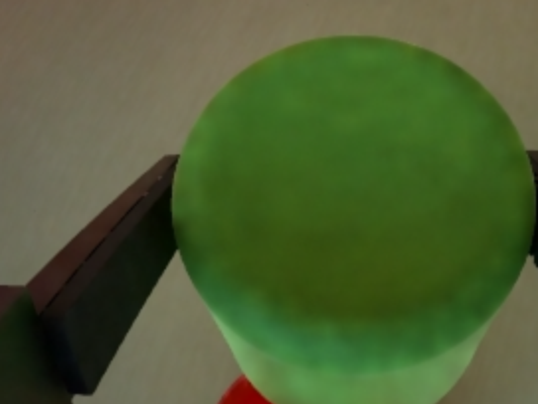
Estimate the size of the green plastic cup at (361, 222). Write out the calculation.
Real size ≈ 5.2 cm
Opposite edges: (207, 310), (519, 134)
Size in pixels = √((519 - 207)² + (310 - 134)²) = 358 px
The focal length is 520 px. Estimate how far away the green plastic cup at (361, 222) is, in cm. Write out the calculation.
Depth = focal length × real size / size in pixels = 520 × 5.2 / 358 = 7.6 cm
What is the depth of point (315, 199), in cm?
7.2
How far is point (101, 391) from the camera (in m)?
0.263
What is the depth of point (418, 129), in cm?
7.4
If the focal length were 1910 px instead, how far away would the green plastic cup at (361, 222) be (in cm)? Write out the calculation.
Depth = focal length × real size / size in pixels = 1910 × 5.2 / 358 = 27.7 cm
